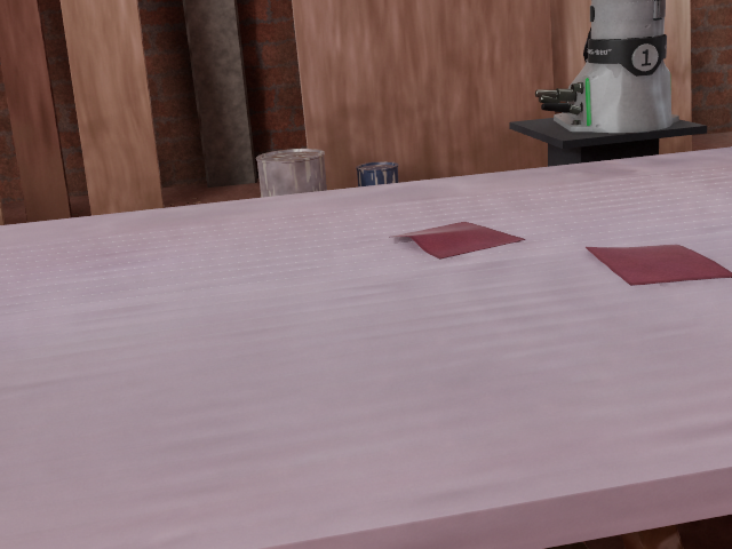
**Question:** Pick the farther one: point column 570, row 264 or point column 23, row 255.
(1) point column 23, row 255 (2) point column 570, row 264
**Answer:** 1

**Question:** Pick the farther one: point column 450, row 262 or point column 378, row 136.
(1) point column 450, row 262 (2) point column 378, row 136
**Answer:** 2

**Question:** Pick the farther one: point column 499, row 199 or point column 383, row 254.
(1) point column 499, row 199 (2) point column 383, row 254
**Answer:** 1

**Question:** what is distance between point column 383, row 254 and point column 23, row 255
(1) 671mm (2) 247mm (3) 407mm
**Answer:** 3

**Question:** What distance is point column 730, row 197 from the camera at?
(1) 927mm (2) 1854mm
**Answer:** 1

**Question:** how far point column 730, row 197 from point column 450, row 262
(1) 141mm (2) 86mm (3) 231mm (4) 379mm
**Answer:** 4

